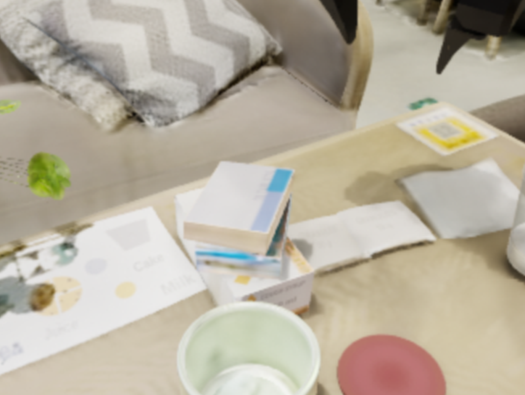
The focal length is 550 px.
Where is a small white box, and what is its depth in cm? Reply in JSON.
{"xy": [260, 205], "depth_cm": 47.3}
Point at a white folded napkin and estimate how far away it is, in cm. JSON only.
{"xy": [461, 213], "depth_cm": 61.6}
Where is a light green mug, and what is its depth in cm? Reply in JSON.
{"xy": [245, 386], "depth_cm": 45.0}
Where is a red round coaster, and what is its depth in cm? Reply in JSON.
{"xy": [388, 384], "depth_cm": 45.2}
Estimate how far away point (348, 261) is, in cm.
56.0
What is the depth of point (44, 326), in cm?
50.5
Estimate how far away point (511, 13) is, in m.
0.384
